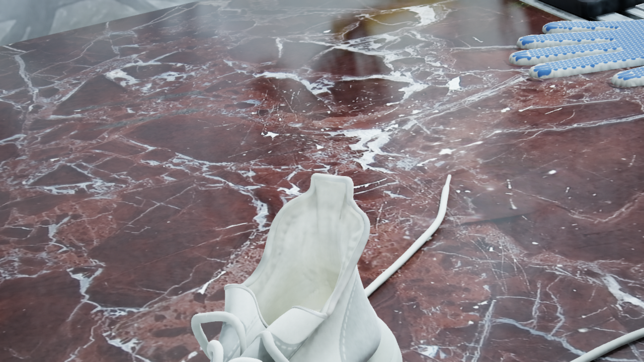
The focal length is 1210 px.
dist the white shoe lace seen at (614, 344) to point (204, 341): 0.201m
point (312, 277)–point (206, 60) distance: 0.548m
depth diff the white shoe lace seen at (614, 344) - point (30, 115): -0.417m
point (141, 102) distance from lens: 1.009m
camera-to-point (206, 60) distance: 1.089m
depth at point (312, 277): 0.572m
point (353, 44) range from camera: 1.080m
